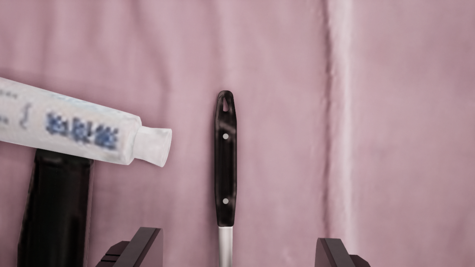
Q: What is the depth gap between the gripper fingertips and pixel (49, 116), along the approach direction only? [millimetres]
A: 175 millimetres
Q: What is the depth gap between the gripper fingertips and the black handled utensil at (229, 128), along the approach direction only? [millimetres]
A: 188 millimetres
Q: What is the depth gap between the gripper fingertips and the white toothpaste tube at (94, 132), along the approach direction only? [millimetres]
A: 169 millimetres
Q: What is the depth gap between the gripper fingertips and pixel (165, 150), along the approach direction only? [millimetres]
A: 178 millimetres
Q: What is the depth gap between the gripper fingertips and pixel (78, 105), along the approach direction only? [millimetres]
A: 178 millimetres
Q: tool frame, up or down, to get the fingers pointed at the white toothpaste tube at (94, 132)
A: Up
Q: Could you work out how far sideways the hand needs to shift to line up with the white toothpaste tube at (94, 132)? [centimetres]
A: Left: 10.1 centimetres
